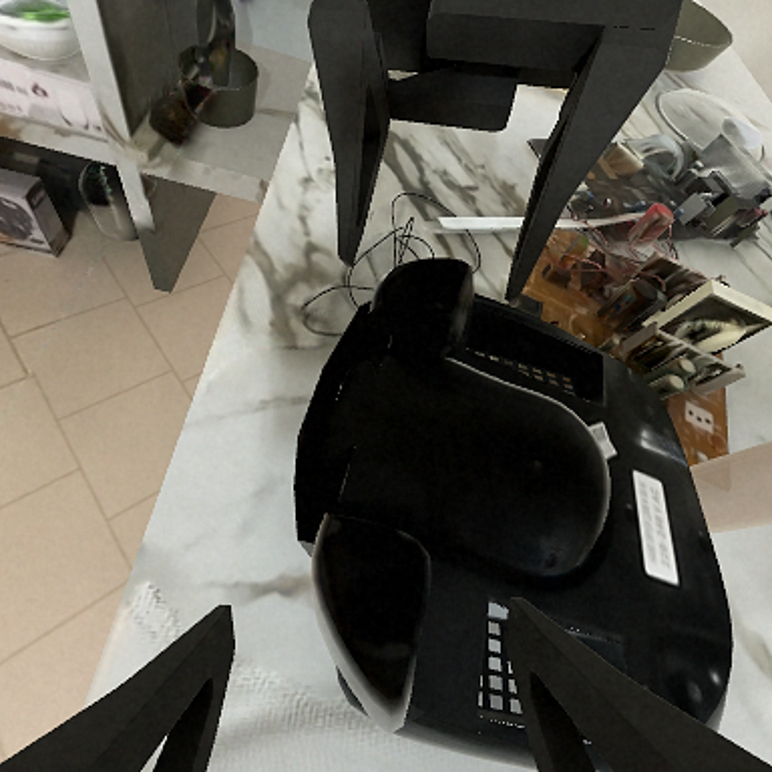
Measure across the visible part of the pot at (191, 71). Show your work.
Real size ≈ 17.8 cm
Opposite edges: (180, 86), (256, 86)
Size in pixels = 256 - 180 = 76 px
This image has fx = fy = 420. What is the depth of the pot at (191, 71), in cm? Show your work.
Distance from the camera = focal length × real size / size in pixels = 420 × 17.8 / 76 = 98.4 cm
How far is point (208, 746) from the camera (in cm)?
8.7
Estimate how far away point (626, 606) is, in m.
0.15
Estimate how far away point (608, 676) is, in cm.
6.7
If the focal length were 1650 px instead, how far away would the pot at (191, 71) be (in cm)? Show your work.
Distance from the camera = focal length × real size / size in pixels = 1650 × 17.8 / 76 = 386.4 cm
